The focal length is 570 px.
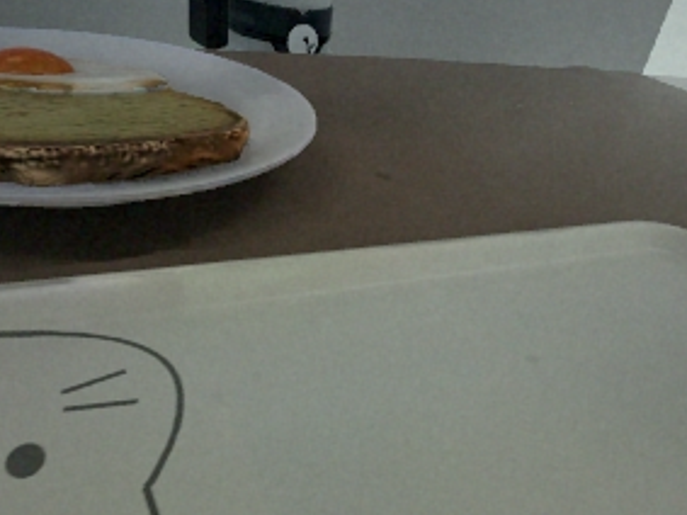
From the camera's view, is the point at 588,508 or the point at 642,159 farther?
the point at 642,159

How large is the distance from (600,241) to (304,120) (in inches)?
5.91

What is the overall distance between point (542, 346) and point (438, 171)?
0.527ft

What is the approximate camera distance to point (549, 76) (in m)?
0.624

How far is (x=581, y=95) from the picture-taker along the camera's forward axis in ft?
1.841

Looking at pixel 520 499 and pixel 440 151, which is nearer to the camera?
pixel 520 499

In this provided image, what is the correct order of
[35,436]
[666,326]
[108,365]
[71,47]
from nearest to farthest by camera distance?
[35,436] → [108,365] → [666,326] → [71,47]

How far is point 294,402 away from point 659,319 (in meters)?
0.150

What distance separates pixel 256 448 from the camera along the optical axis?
0.137 m

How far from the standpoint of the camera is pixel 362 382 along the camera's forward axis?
16.2 cm

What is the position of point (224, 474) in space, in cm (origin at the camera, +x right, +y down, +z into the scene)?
(-2.7, 5.1, 12.9)

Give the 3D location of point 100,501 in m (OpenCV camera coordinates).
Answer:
(-0.052, 0.052, 0.120)

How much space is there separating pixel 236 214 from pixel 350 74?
0.289 m

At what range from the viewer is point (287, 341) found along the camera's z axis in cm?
17.3

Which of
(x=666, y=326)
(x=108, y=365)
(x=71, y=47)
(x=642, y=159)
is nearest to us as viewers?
(x=108, y=365)

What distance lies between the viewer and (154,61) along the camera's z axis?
1.133ft

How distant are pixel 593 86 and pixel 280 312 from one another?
1.822 ft

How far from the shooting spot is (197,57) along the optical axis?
0.355 m

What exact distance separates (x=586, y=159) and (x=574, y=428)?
0.910 feet

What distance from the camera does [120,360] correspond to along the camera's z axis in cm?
15.7

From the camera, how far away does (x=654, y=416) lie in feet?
0.543

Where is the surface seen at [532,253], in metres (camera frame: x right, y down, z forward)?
(0.081, -0.001, 0.237)
